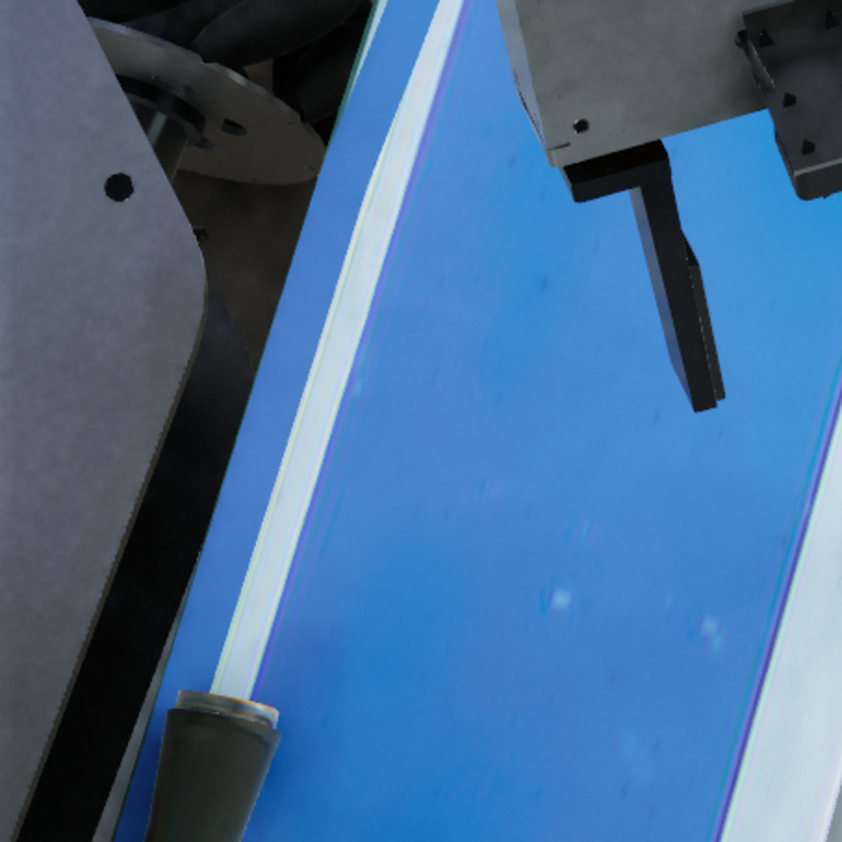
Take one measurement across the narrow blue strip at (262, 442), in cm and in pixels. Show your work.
Physical size ≈ 1.5 cm
Endpoints: (239, 434), (285, 450)
Size in the image = √((285 - 239)² + (450 - 434)²) = 49 px
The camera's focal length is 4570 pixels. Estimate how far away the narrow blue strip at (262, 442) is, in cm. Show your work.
Distance from the camera = focal length × physical size / size in the image = 4570 × 1.5 / 49 = 139.9 cm
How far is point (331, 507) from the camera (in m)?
1.359
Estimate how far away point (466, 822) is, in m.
1.329
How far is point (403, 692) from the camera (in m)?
1.341
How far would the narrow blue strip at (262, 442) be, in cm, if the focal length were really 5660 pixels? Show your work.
Distance from the camera = focal length × physical size / size in the image = 5660 × 1.5 / 49 = 173.3 cm
